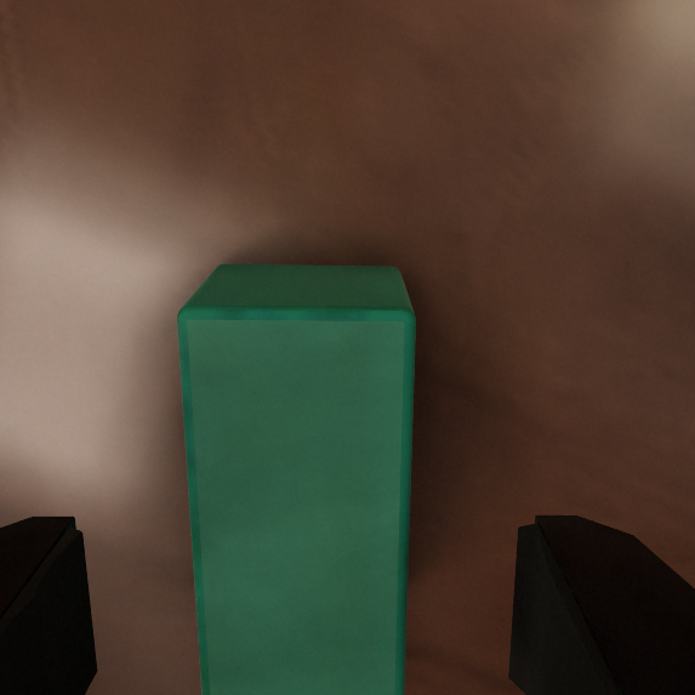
Find the distance between pixel (110,617) and the camera. Reply in plain English.
In camera coordinates, pixel (110,617) has a depth of 14.2 cm.
Find the distance between the green block at (340,382) and the camera. Reply in plain English.
In camera coordinates, the green block at (340,382) has a depth of 9.8 cm.
Find the distance between pixel (63,355) and the camera. Reply in plain English.
In camera coordinates, pixel (63,355) has a depth of 12.8 cm.
Find the distance between pixel (52,689) and the camera. Reply in plain English.
In camera coordinates, pixel (52,689) has a depth of 8.2 cm.
Find the distance between pixel (311,347) and the camera. Reply in plain English.
In camera coordinates, pixel (311,347) has a depth of 9.6 cm.
Find the distance between pixel (328,283) and the camera. Reply in plain English.
In camera coordinates, pixel (328,283) has a depth of 10.9 cm.
Tell me the distance between the camera and pixel (528,516). Reply in plain English.
Measured from the camera, pixel (528,516) is 13.5 cm away.
I'd like the distance from the camera to pixel (140,516). Reply in plain English.
The scene depth at pixel (140,516) is 13.6 cm.
